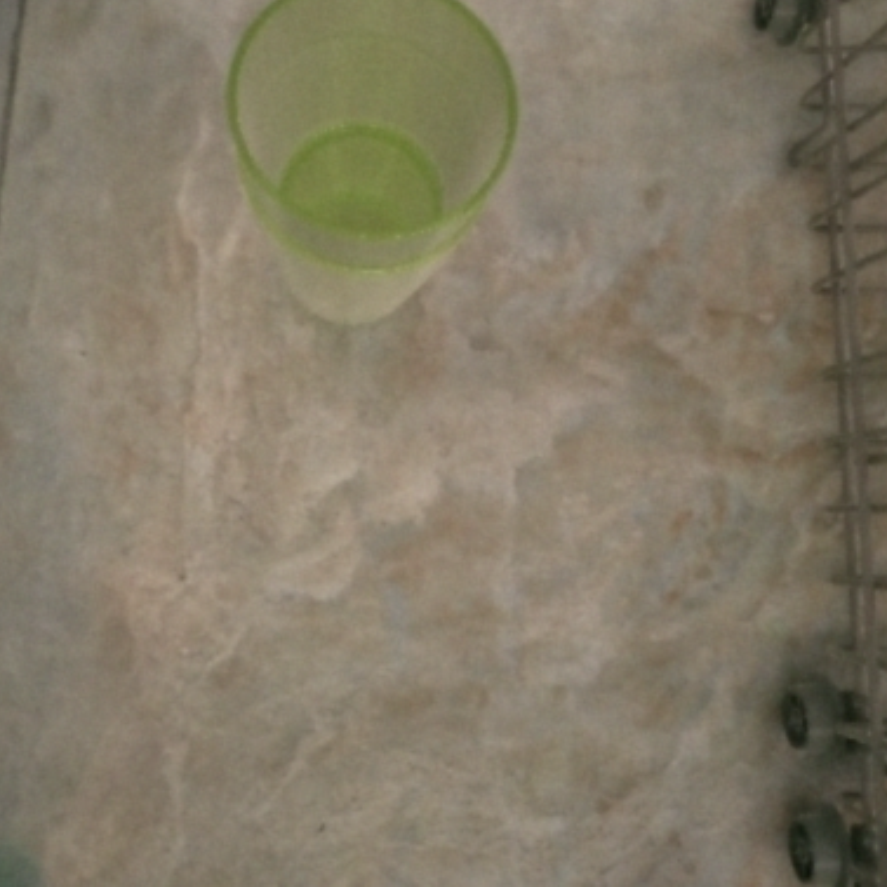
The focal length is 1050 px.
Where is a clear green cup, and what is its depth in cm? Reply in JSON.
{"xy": [323, 88], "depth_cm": 36.1}
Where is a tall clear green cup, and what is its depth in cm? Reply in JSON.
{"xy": [311, 276], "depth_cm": 35.3}
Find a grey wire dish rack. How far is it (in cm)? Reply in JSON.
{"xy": [827, 728], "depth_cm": 43.4}
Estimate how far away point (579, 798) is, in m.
0.44
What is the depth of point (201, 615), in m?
0.43
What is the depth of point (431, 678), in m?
0.44
